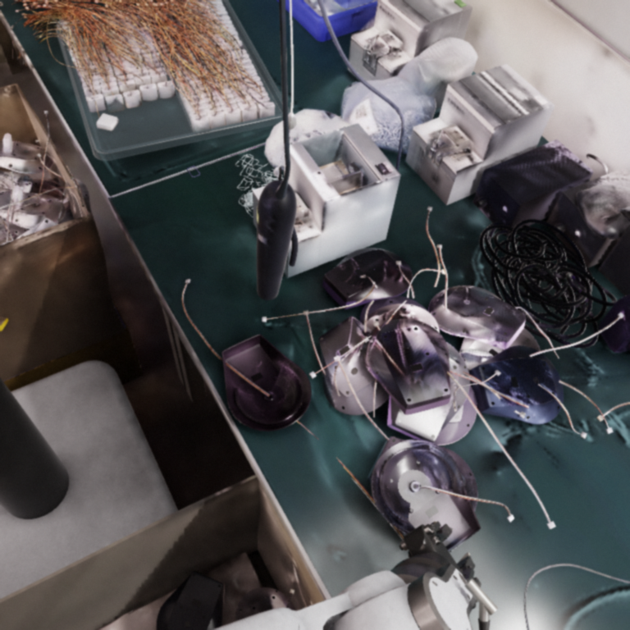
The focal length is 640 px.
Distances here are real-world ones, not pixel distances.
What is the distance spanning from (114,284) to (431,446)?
1319mm

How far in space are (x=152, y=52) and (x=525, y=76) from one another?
28.15 inches

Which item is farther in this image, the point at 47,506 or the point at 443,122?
the point at 47,506

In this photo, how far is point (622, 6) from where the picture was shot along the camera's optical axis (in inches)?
38.72

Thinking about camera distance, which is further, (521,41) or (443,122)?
(521,41)

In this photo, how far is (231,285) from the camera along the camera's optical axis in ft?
3.237

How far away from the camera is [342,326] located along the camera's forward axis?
0.905m

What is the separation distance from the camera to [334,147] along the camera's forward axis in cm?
100.6

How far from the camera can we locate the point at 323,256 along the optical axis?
100.3 centimetres

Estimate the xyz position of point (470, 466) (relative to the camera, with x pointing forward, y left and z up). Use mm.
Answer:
(848, -205, -200)

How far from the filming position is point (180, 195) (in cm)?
108.4

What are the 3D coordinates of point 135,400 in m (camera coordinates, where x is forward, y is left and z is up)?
(1.674, 0.467, -0.223)

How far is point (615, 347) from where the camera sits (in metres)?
0.943

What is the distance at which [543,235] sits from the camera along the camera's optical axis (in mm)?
1052

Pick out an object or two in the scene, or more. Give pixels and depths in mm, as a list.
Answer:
- screw feeder (467, 128): 1062 mm
- purple housing (414, 472): 804 mm

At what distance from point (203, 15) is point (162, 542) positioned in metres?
1.024

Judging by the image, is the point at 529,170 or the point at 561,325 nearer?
the point at 561,325

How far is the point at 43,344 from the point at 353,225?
804 millimetres
